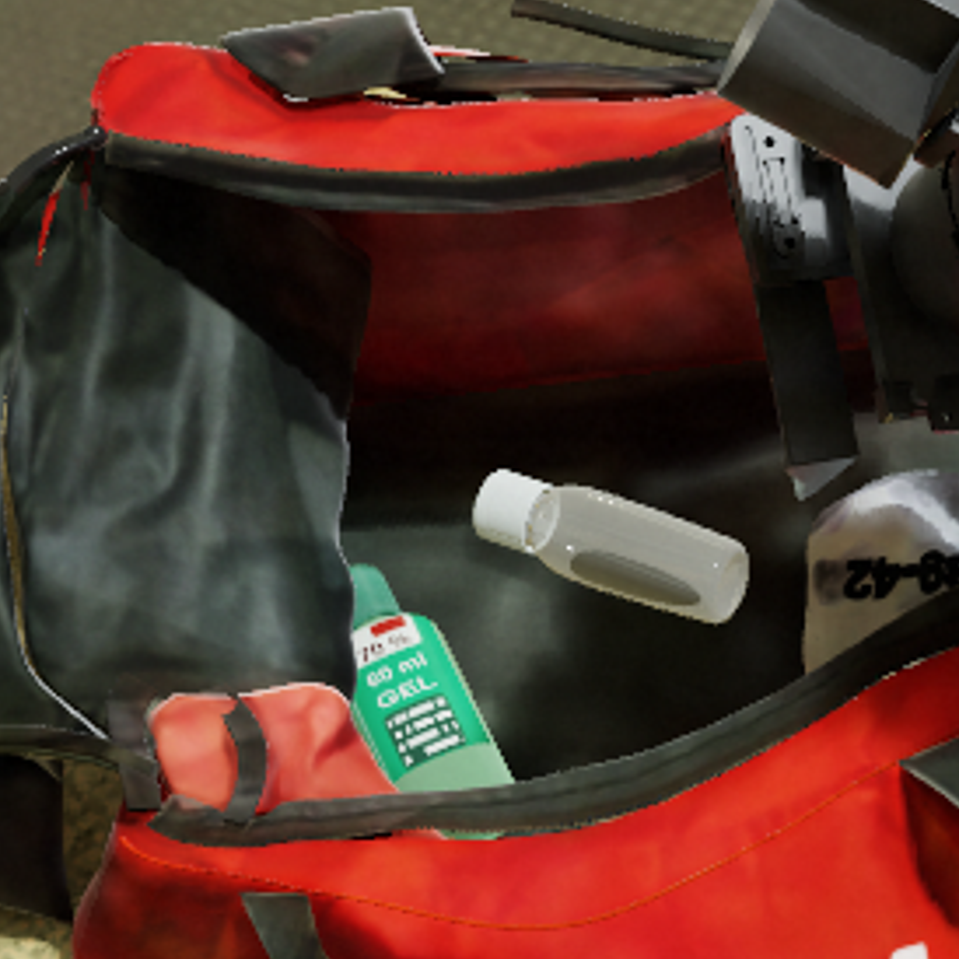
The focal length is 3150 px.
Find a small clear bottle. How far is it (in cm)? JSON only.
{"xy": [708, 568], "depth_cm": 104.3}
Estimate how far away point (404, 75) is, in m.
1.02
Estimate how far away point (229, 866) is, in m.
0.93
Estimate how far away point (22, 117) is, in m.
2.69
